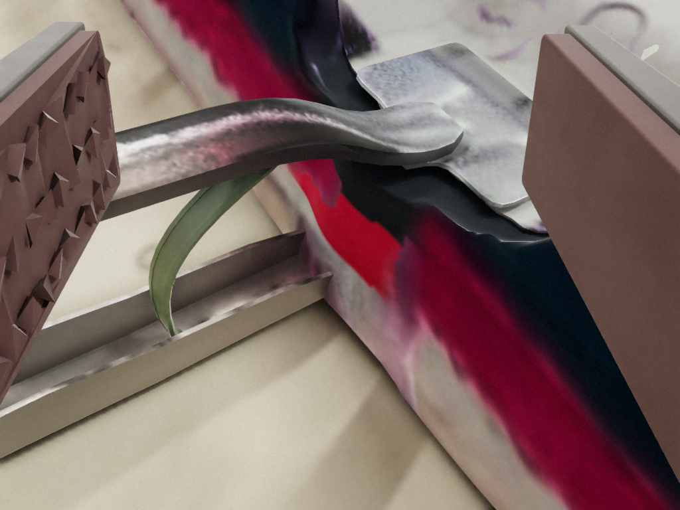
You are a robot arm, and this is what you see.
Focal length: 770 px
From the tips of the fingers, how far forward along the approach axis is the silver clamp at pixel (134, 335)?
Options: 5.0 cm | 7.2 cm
5.0 cm
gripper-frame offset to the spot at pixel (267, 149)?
left 1.0 cm, down 1.9 cm and forward 3.3 cm
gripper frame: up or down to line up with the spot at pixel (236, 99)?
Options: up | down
down
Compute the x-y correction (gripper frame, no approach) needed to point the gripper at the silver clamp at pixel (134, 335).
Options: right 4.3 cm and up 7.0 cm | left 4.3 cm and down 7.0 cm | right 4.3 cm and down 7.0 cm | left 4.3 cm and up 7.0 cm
left 4.3 cm and down 7.0 cm
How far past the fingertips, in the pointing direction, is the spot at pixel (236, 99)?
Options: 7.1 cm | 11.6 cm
11.6 cm
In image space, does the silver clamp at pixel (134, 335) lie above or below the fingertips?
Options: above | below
below
